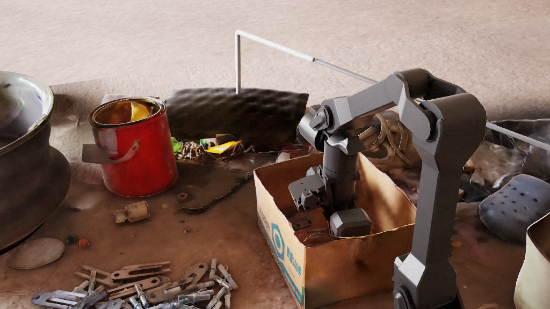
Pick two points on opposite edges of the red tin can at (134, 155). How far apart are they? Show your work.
Physical size ≈ 21.4 cm
Edge pixels: (124, 98), (141, 196)
Size in the image = √((141 − 124)² + (196 − 98)²) = 99 px
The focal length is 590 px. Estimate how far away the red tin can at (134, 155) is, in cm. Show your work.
Depth = focal length × physical size ÷ size in the image = 590 × 21.4 ÷ 99 = 127.5 cm
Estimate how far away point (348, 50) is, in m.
1.97
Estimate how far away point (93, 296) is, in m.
0.97
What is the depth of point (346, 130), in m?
0.93
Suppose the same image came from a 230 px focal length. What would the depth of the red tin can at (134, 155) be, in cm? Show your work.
Depth = focal length × physical size ÷ size in the image = 230 × 21.4 ÷ 99 = 49.7 cm
